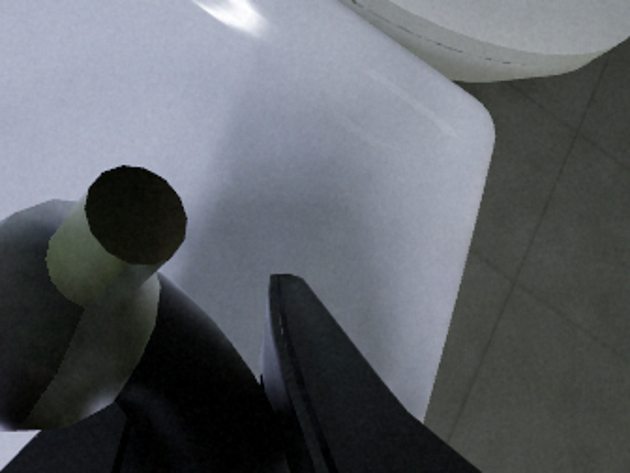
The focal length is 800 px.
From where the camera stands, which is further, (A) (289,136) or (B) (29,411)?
(A) (289,136)

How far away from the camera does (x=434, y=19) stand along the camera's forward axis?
755mm

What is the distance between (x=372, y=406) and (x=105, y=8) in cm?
21.1

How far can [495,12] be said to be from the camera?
0.768 meters

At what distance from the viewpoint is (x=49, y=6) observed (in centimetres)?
24.2

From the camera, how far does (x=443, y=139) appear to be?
27.3 centimetres

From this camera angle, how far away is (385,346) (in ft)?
0.818

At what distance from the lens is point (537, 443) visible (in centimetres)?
117.9

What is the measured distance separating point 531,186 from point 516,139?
7.9cm

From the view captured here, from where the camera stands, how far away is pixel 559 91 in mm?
1372

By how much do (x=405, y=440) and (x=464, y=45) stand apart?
75.7 centimetres

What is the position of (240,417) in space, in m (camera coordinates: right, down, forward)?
(-0.006, 0.015, 0.067)

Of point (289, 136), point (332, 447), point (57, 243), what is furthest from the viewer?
point (289, 136)

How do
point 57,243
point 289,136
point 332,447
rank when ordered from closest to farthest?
point 57,243 < point 332,447 < point 289,136

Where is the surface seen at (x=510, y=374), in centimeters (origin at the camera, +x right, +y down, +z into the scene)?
(27.4, 19.3, 119.2)

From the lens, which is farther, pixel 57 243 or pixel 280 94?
pixel 280 94

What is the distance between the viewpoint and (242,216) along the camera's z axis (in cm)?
24.9

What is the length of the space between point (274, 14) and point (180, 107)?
0.148 feet

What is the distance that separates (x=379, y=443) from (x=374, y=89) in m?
0.213

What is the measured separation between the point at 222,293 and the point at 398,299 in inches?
2.18

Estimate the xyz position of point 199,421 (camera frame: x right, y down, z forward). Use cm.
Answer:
(-0.9, 1.4, 6.2)

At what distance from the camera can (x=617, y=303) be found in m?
1.298
